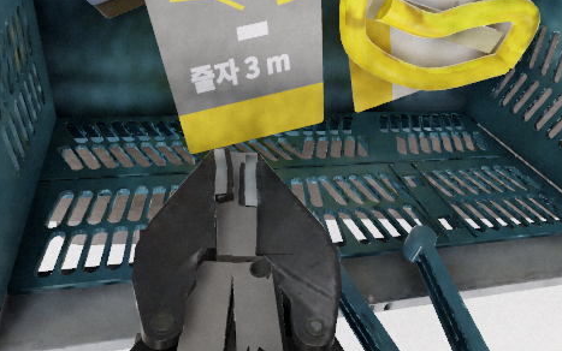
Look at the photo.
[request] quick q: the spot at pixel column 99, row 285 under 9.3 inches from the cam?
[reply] Yes
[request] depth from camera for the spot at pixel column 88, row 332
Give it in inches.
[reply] The spot at pixel column 88, row 332 lies at roughly 5.3 inches from the camera.
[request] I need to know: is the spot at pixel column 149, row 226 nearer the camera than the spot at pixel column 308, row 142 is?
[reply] Yes
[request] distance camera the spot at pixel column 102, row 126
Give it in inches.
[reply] The distance from the camera to the spot at pixel column 102, row 126 is 9.3 inches.
